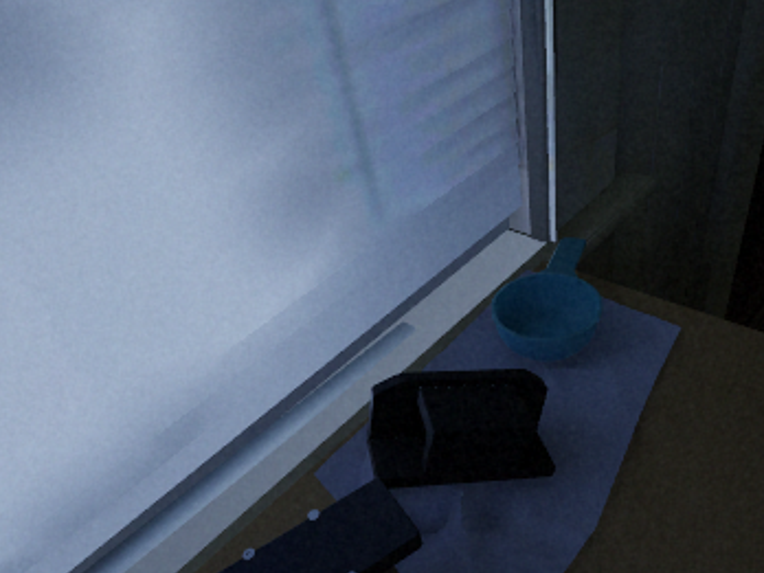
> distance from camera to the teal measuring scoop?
437 millimeters
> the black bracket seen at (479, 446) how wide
59 millimeters
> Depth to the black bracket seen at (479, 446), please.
322 millimeters
